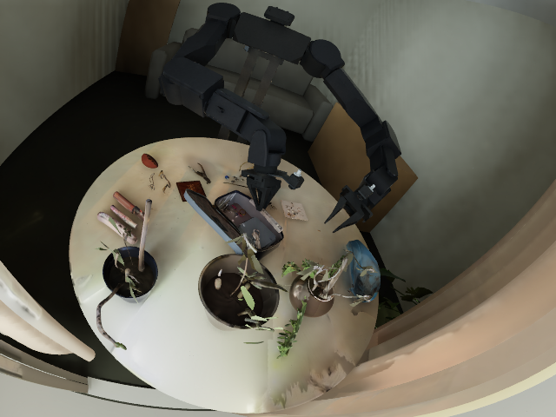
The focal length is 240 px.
Question: From the camera's viewpoint, is the spot at x=103, y=333 closer in than the white earring card seen at x=288, y=210? Answer yes or no.
Answer: yes

Question: Can you tell how far the potted plant seen at x=121, y=273 is from the camera? Tell me briefly.
Answer: I'd say 36.5 centimeters.

Question: which of the spot at x=490, y=112 and the spot at x=55, y=239 does the camera see from farther away
Tell me briefly.
Answer: The spot at x=490, y=112, I'd say.

Question: Estimate depth: the spot at x=59, y=352. Tell me briefly.
Answer: The depth is 50.2 centimeters.

Question: From the spot at x=93, y=169, how far is the potted plant seen at x=121, y=273? Tell me briefly.
Answer: About 148.3 centimeters apart.

Question: At what distance from the camera does the spot at x=93, y=169 appear? Tell me briefly.
Answer: I'd say 134.9 centimeters.

Question: camera to the spot at x=415, y=136 distance pls
Tell me briefly.
Answer: Its depth is about 181.2 centimeters.

Question: So how far is the spot at x=490, y=112 from the white earring card seen at x=288, y=210? Tell me briefly.
Answer: About 166.9 centimeters apart.

